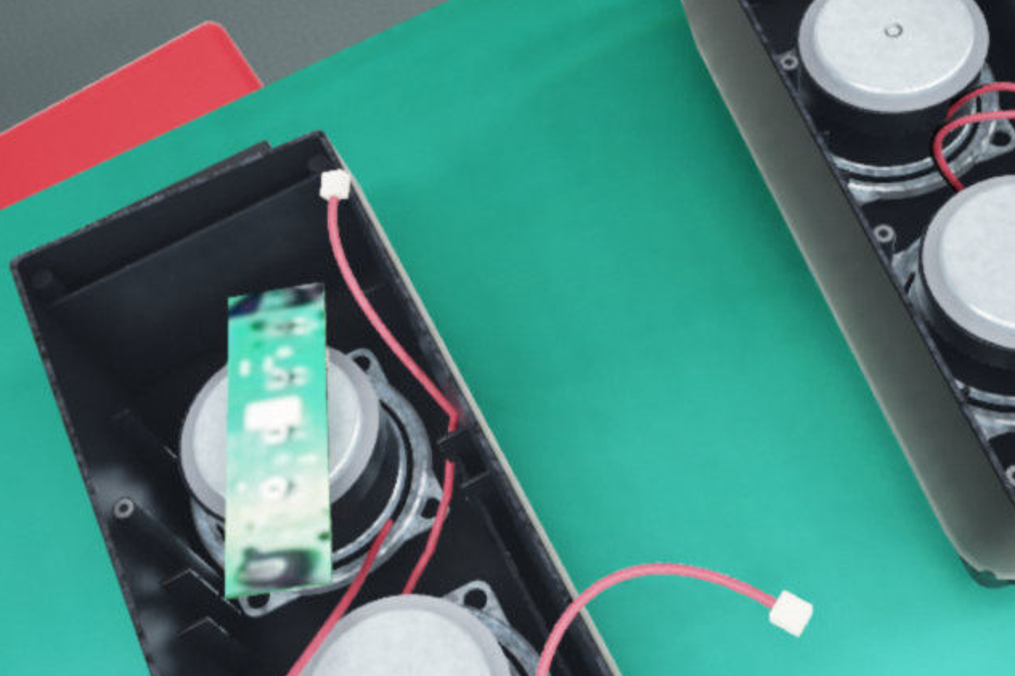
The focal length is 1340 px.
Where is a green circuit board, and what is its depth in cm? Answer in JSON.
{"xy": [259, 503], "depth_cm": 32.8}
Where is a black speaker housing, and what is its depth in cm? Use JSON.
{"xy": [1004, 289], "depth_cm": 33.8}
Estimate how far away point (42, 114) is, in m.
0.89
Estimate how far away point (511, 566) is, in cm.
32.5
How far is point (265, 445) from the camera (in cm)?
33.6
